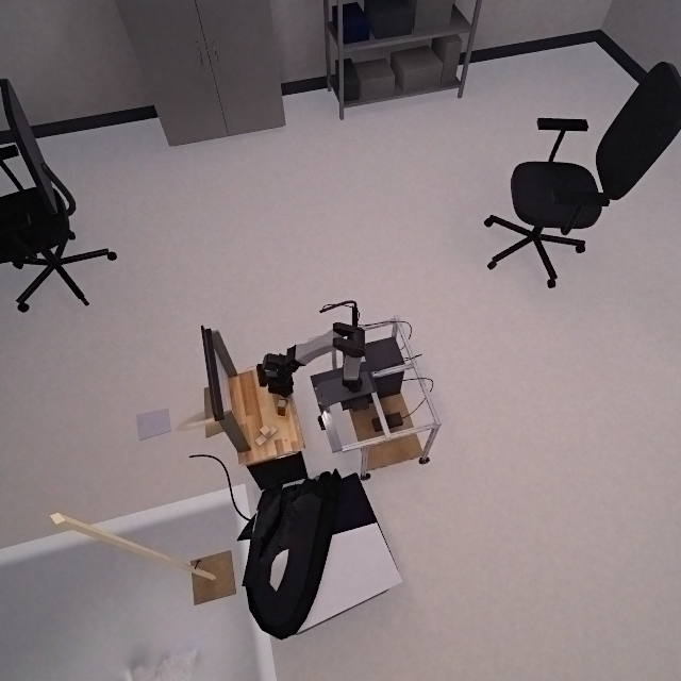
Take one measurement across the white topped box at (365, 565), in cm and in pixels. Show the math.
Real size: about 26.2 cm
Endpoints: (327, 554), (399, 575)
Size in the image = sqrt((399 - 327)^2 + (575 - 554)^2) = 75 px
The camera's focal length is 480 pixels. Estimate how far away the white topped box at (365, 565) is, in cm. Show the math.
Depth = focal length * real size / size in the image = 480 * 26.2 / 75 = 167.7 cm
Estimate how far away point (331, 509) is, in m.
1.76
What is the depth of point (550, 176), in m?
2.71
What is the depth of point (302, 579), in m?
1.62
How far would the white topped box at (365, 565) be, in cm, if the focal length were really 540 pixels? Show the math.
Depth = focal length * real size / size in the image = 540 * 26.2 / 75 = 188.6 cm
